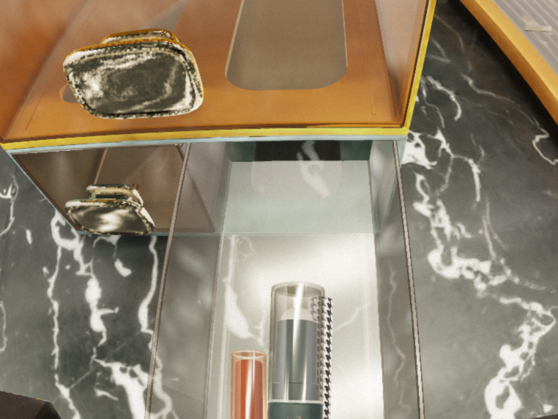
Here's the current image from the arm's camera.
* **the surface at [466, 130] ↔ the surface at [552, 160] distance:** 0.06 m
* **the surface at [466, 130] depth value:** 0.24 m
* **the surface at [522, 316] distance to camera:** 0.18 m
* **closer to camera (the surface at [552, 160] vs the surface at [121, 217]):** The surface at [121, 217]
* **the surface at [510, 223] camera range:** 0.20 m
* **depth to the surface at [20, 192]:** 0.24 m
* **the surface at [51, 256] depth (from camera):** 0.22 m
